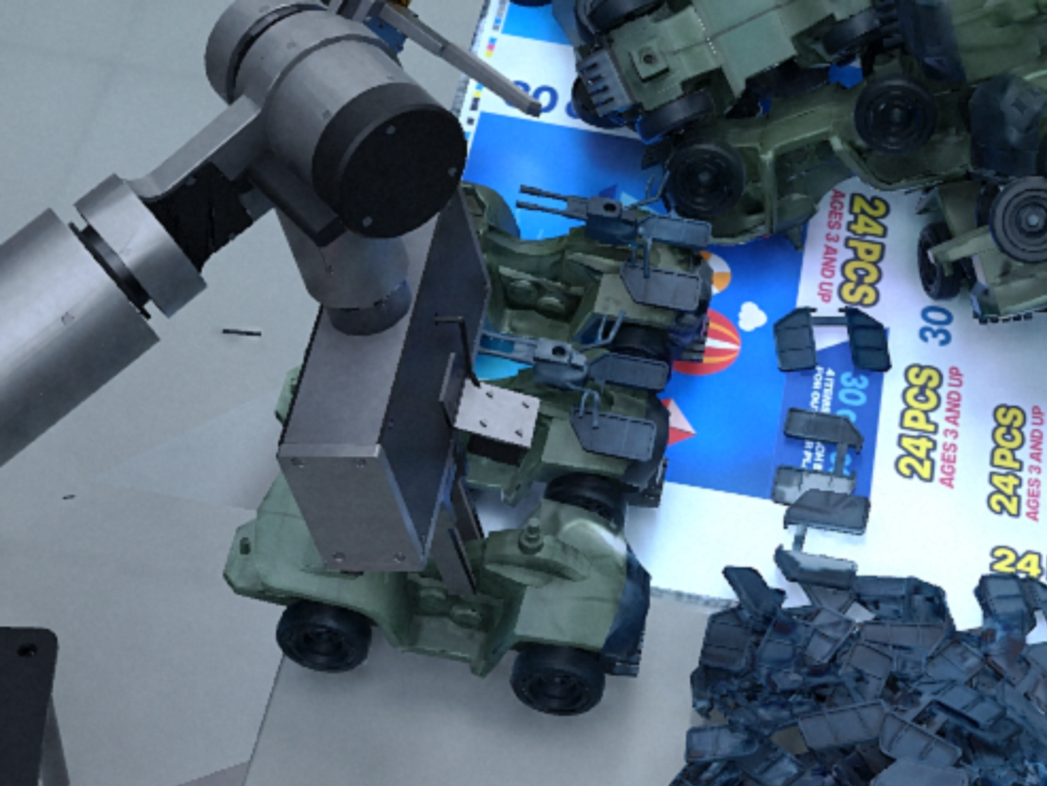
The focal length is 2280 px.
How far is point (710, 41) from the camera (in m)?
1.253
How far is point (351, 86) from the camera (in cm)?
77.6
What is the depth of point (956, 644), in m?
1.144
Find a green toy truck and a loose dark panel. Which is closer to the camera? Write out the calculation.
Green toy truck: at (580, 619), depth ≈ 105.1 cm
Loose dark panel: at (863, 330), depth ≈ 128.4 cm
Comparison: 105.1 < 128.4
Answer: green toy truck
